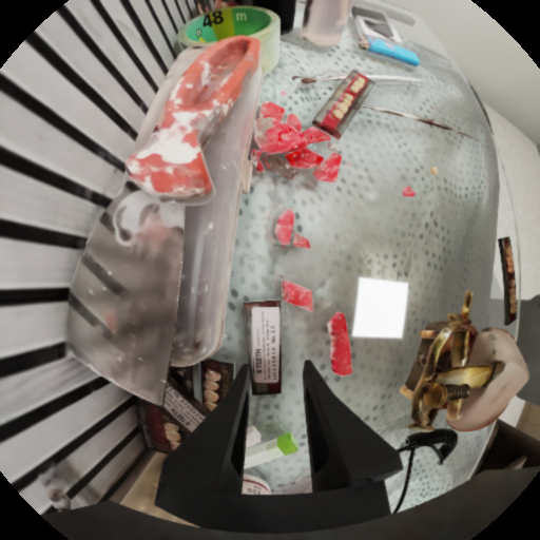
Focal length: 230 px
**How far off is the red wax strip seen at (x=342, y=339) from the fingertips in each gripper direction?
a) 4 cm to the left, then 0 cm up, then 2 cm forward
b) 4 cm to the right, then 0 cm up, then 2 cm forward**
b)

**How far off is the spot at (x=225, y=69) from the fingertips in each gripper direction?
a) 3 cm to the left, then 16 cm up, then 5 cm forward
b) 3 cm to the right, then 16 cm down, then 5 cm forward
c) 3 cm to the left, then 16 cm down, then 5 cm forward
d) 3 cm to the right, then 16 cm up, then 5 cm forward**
a)

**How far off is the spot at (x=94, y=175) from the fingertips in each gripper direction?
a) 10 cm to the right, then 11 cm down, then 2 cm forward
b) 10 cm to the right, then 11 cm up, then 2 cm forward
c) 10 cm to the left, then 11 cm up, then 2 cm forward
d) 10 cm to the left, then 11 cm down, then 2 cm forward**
c)

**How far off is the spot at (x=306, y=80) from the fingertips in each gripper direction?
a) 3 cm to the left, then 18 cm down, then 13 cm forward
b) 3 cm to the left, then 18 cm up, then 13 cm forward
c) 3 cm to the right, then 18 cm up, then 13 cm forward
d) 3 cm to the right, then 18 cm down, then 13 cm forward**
c)

